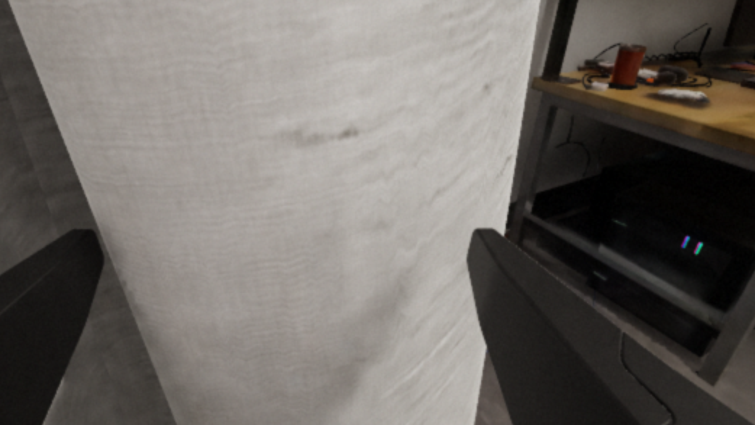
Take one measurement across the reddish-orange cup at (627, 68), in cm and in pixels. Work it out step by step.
True size ≈ 13.4 cm
Edge pixels: (624, 83), (633, 45)
Size in the image = sqrt((633 - 624)^2 + (83 - 45)^2) = 39 px
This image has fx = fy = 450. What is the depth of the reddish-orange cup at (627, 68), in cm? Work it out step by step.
Distance = focal length * true size / size in the image = 450 * 13.4 / 39 = 154.6 cm
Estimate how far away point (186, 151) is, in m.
0.079
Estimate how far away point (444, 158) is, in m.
0.105
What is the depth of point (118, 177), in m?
0.083
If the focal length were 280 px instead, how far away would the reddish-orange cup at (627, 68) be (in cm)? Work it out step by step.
Distance = focal length * true size / size in the image = 280 * 13.4 / 39 = 96.2 cm
